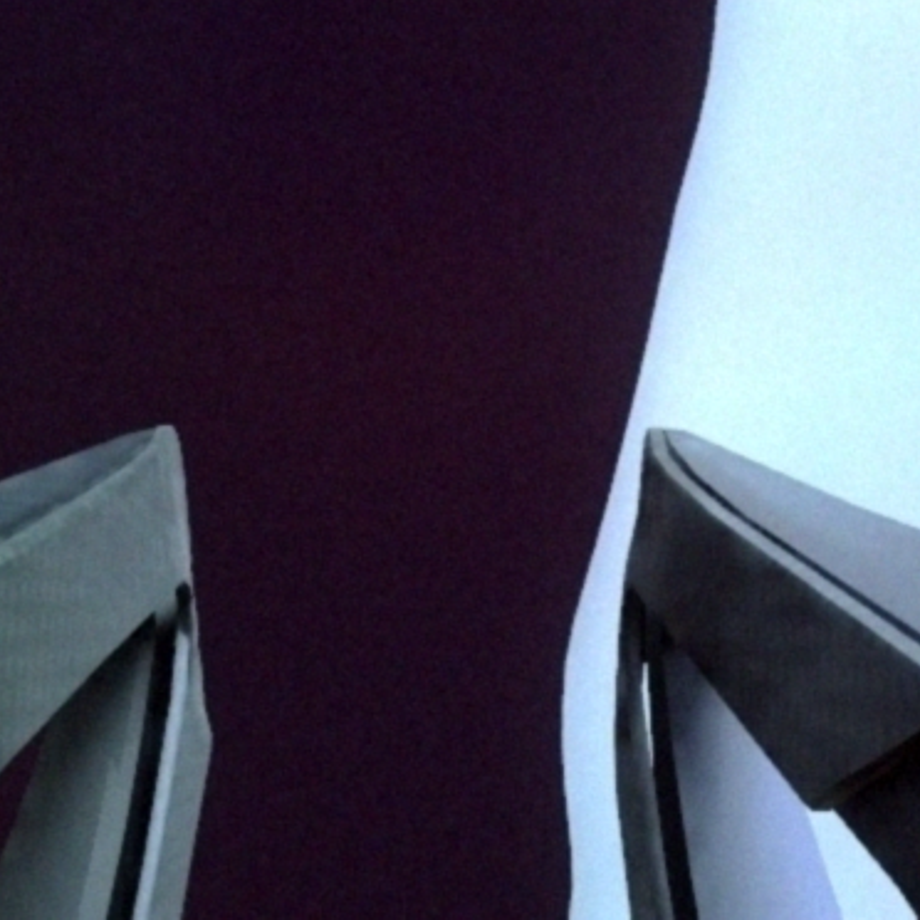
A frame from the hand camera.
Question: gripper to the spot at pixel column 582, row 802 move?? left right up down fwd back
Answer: Right by 0.023 m, down by 0.090 m, forward by 0.068 m

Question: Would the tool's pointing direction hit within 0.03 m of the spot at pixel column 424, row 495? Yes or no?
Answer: No

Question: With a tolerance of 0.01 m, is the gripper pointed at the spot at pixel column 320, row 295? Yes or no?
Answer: No

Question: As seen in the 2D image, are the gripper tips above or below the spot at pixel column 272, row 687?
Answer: Above

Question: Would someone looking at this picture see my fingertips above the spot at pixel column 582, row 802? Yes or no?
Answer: Yes

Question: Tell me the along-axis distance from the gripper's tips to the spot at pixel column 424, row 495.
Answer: 0.082 m

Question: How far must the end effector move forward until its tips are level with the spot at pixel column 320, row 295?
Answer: 0.091 m

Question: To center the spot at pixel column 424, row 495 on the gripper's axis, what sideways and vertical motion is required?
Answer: Right by 0.001 m, down by 0.048 m

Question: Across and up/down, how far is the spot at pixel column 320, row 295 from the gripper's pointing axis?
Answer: Left by 0.012 m, down by 0.023 m

